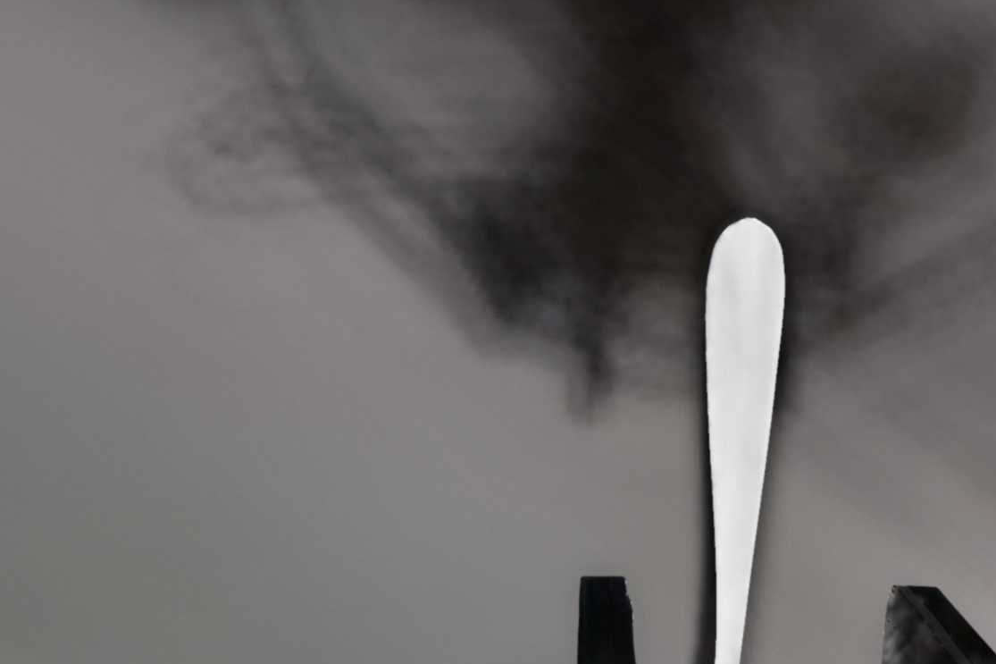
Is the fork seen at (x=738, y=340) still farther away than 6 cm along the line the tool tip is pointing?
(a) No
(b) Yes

a

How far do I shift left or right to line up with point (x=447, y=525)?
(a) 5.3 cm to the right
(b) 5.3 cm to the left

b

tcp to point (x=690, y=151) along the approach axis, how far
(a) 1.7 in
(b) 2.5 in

a

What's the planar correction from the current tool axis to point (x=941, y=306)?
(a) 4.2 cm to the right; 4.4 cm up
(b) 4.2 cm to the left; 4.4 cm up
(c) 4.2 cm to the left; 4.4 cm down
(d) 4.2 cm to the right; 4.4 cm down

a

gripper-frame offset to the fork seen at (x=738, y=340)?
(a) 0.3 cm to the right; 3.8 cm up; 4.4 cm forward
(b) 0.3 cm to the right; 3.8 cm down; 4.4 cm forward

a

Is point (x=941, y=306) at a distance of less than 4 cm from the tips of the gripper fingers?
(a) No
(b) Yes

a

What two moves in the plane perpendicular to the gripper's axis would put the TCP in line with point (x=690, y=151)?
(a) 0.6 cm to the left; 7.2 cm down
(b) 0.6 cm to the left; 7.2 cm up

b

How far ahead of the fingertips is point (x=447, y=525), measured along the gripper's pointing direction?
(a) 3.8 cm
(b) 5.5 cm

b

